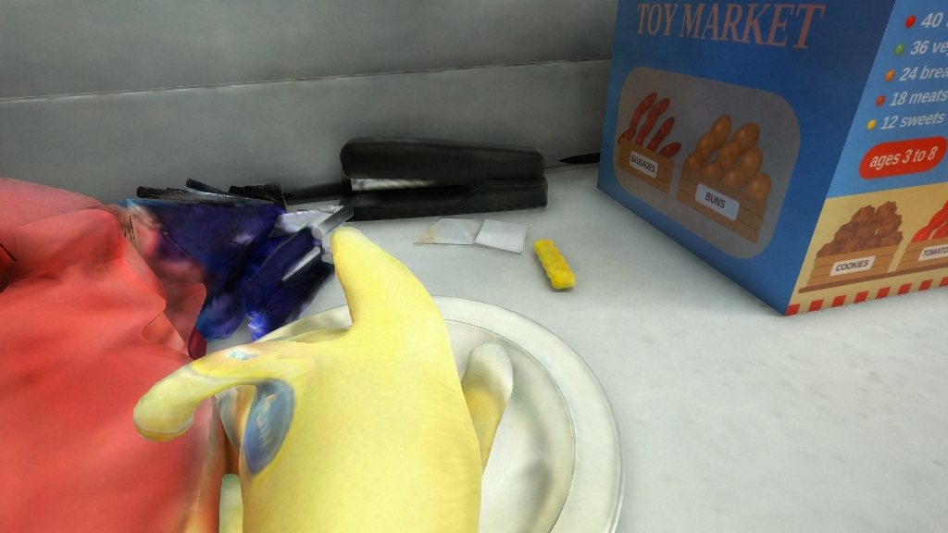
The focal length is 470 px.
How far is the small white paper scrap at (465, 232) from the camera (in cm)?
34.9
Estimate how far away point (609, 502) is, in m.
0.129
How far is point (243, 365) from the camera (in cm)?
10.4
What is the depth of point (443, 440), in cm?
10.5
